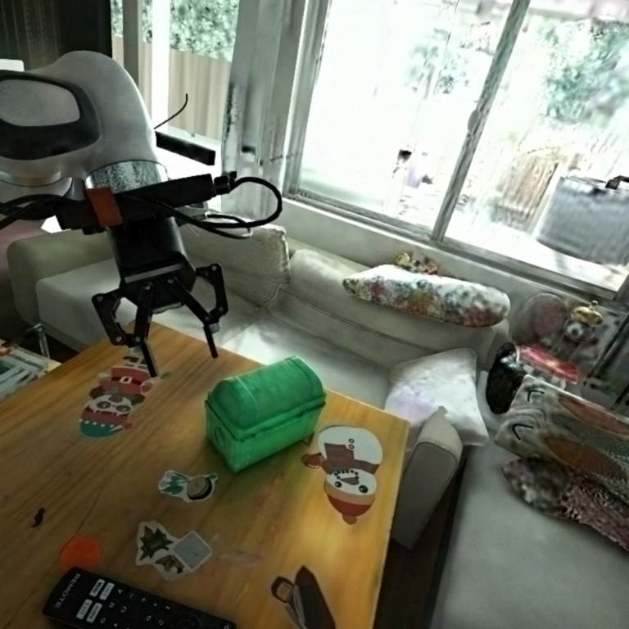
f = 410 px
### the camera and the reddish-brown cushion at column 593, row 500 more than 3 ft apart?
Yes.

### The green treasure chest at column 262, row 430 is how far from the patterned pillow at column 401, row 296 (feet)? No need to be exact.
Best guess: 4 ft.

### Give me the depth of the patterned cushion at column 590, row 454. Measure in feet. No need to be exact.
I'd estimate 4 ft.

